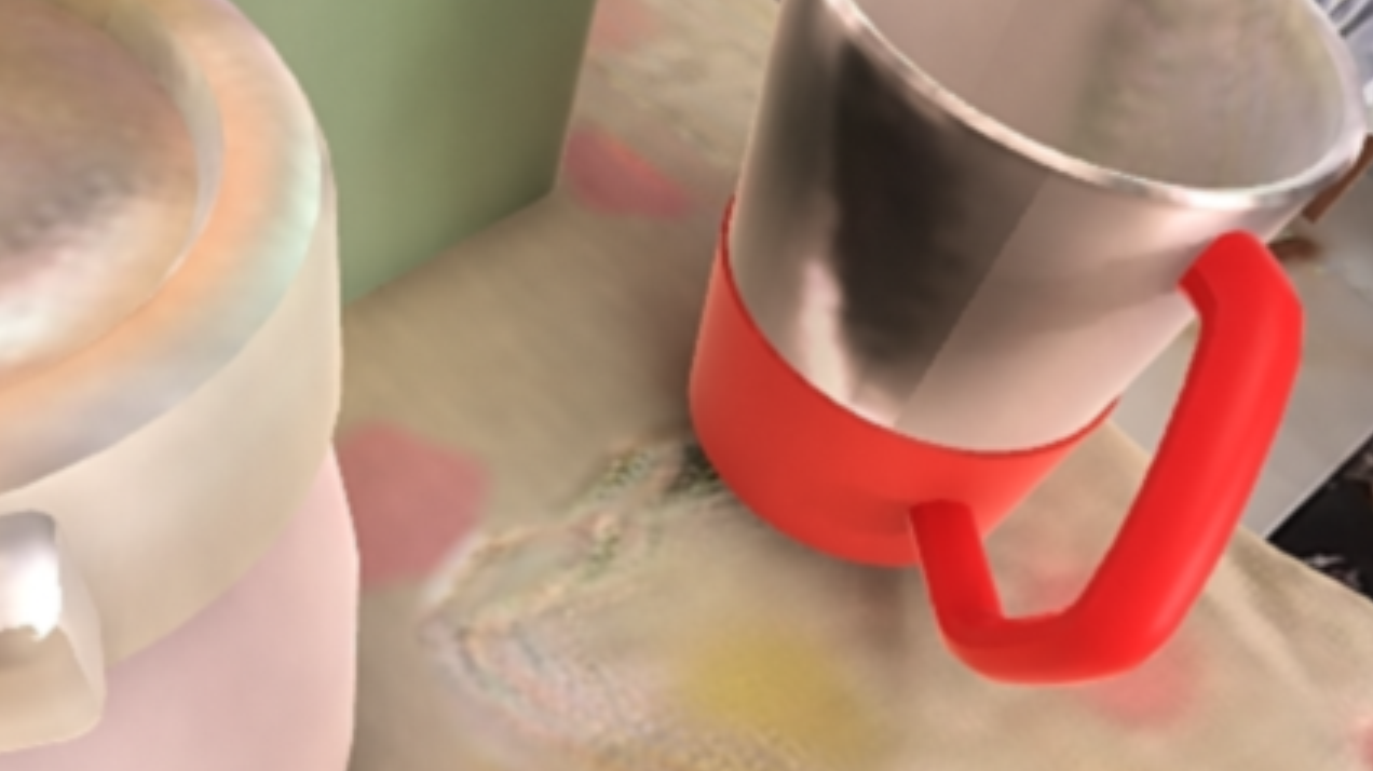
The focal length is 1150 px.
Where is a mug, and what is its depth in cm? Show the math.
Position in the image: (905, 319)
Edge pixels: (738, 179), (1301, 339)
Span in pixels = √((1301 - 738)² + (339 - 179)²) = 585 px
True span ≈ 7.2 cm
Depth = focal length · true span / span in pixels = 1150 · 7.2 / 585 = 14.2 cm
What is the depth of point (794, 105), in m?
0.14
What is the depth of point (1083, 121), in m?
0.18
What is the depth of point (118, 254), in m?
0.07
